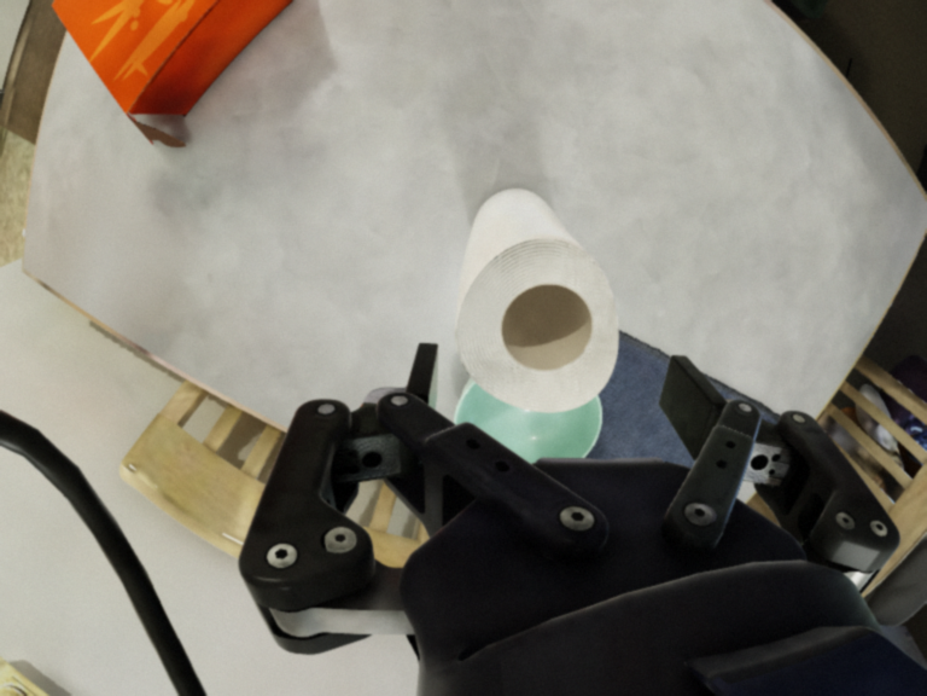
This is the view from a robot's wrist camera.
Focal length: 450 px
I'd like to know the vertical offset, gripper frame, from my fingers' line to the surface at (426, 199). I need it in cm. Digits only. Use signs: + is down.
-3.2
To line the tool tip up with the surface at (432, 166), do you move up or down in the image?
up
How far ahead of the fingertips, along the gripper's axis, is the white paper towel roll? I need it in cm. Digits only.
12.3
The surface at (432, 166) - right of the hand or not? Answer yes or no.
no
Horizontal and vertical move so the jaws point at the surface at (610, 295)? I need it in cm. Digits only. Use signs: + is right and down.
(2.8, -1.9)
